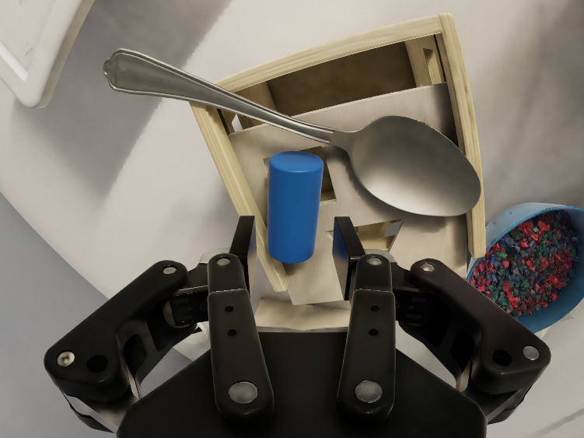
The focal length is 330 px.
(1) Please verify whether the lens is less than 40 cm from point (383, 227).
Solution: yes
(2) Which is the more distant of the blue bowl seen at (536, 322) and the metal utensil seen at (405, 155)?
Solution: blue bowl
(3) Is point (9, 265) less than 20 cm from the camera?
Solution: no
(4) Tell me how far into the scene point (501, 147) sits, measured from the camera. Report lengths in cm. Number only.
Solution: 27.3
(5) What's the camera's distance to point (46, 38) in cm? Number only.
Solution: 16.5
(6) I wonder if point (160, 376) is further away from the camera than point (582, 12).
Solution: yes
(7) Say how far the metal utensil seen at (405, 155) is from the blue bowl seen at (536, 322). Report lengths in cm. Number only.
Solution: 31.4
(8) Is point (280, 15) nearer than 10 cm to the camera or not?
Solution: no
